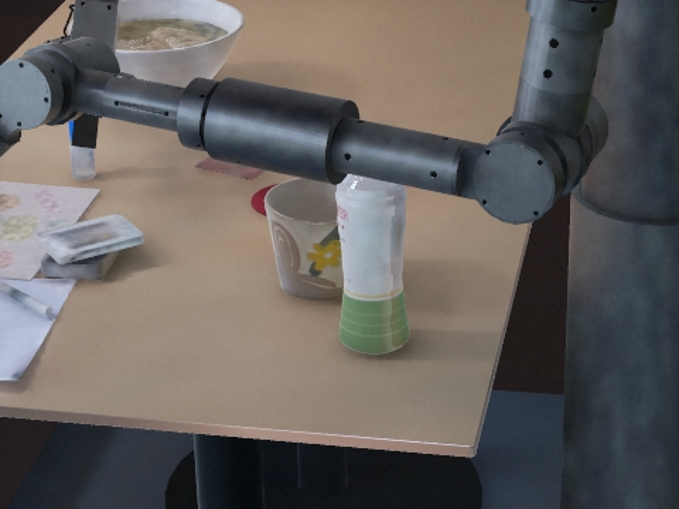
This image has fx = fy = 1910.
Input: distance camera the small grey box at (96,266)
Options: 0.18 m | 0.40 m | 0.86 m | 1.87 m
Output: 1.87 m
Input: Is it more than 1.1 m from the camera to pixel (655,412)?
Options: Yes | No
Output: Yes
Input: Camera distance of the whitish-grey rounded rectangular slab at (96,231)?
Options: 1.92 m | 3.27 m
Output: 1.92 m
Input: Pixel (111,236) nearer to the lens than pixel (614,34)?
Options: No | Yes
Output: No
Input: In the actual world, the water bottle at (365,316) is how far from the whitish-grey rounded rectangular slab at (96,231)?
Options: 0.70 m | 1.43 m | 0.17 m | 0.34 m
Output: 0.34 m
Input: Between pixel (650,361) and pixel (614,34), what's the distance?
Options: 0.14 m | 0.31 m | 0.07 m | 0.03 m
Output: 0.31 m
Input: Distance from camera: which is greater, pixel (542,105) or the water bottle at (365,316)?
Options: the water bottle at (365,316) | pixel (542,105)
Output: the water bottle at (365,316)
